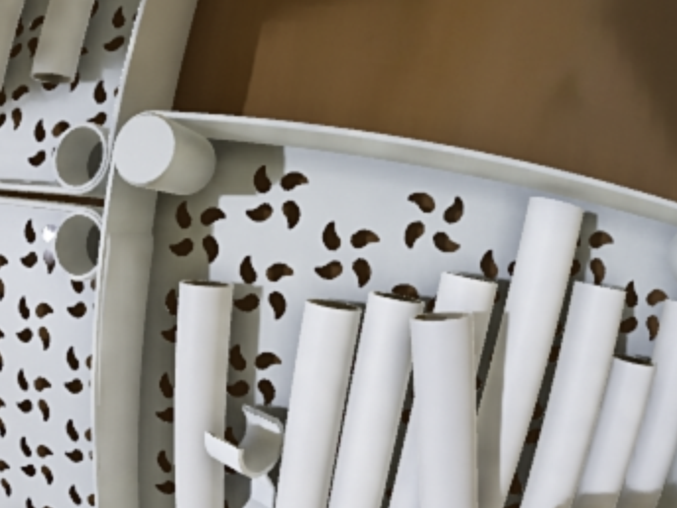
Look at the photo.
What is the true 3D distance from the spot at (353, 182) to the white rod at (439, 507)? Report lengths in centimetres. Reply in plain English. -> The direct distance between the spot at (353, 182) and the white rod at (439, 507) works out to 10.1 cm.
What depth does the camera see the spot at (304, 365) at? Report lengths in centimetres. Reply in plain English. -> Looking through the camera, the spot at (304, 365) is about 15.2 cm away.
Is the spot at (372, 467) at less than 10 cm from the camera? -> No
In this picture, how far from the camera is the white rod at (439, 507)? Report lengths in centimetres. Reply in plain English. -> Looking through the camera, the white rod at (439, 507) is about 13.1 cm away.
